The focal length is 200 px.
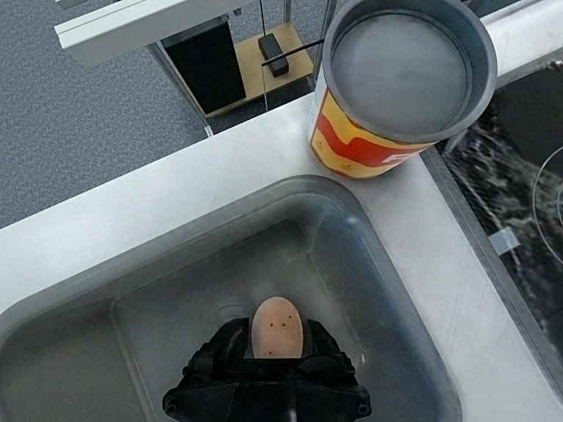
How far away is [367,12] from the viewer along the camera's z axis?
0.09 meters

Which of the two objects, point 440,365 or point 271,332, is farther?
point 271,332

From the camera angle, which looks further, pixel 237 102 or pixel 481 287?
pixel 237 102

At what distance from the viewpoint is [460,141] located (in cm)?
12.5

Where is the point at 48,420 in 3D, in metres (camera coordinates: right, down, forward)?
(-0.142, 0.128, 0.122)

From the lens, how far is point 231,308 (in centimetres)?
17.9

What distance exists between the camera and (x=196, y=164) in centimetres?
12.7

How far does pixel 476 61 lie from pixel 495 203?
0.09 m

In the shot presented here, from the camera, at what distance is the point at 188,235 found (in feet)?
0.38

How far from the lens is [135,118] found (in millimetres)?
804

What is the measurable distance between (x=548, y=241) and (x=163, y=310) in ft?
0.92

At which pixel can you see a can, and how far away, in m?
(429, 52), 0.085 m

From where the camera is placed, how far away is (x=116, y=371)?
16.1 cm

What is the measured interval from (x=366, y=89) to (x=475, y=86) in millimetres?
42

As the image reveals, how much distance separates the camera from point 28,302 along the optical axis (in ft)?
0.37

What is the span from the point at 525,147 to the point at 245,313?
0.23m

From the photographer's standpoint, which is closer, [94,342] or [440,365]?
[440,365]

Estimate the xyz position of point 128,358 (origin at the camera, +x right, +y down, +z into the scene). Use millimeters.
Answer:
(-131, 127, 172)
